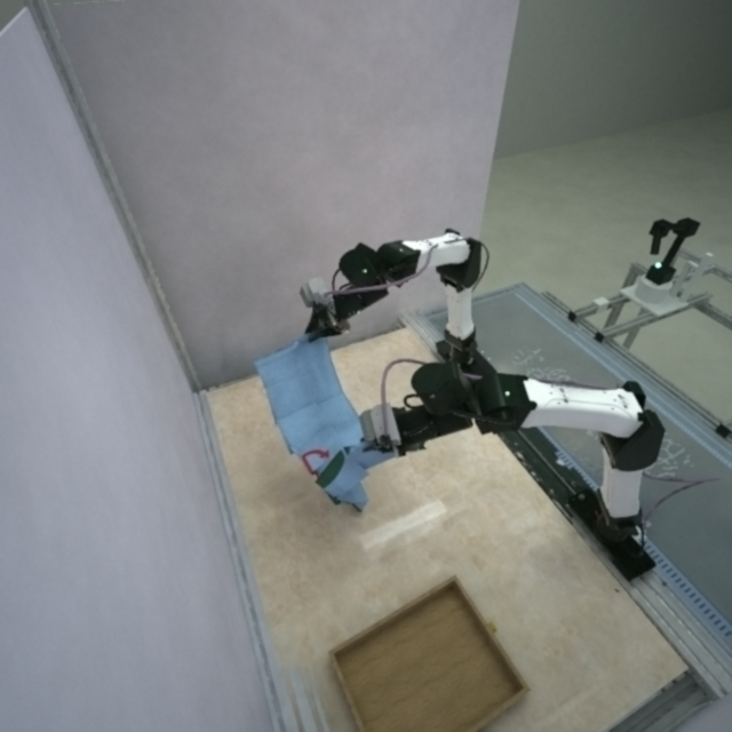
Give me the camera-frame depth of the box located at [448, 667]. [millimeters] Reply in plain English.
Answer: The distance from the camera to the box located at [448, 667] comes out to 838 mm.
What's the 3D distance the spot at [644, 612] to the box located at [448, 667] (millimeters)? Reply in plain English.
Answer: The real-world distance between the spot at [644, 612] and the box located at [448, 667] is approximately 429 mm.
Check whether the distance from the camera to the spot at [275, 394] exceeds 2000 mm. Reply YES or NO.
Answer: NO
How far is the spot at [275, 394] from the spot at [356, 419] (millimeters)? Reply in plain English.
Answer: Between the spot at [275, 394] and the spot at [356, 419], the distance is 191 mm.
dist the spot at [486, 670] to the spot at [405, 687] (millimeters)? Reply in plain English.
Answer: From the spot at [486, 670] to the spot at [405, 687] it is 157 mm.
